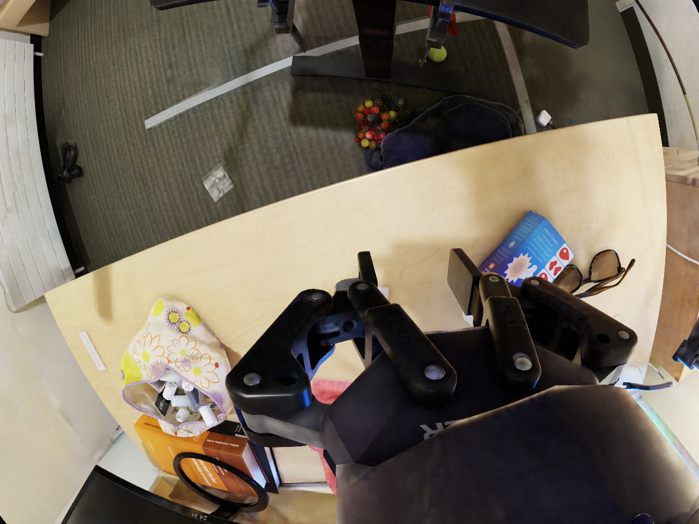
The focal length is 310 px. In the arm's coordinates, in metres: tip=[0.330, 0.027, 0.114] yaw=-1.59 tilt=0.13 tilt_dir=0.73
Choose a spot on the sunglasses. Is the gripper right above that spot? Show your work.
Sunglasses: pixel (607, 269)
Going straight down, the gripper lands at: (393, 209)
Gap right in the image ≈ 0.321 m
Gap up in the image ≈ -0.082 m
Image right, in the arm's axes = (cos(yaw), sin(yaw)) = (cos(-1.59), sin(-1.59)) = (-0.019, -1.000)
Image up, in the arm's axes = (-sin(yaw), cos(yaw)) = (1.000, -0.019)
Move = gap right * image right + gap up * image up = 0.321 * (-0.019, -1.000) + (-0.082) * (1.000, -0.019) = (-0.088, -0.319) m
Target = tip + move = (0.330, 0.027) + (-0.088, -0.319) = (0.242, -0.292) m
Length of the move = sqrt((-0.088)^2 + (-0.319)^2) = 0.331 m
Lined up (within 0.02 m)? 0.331 >= 0.02, so no
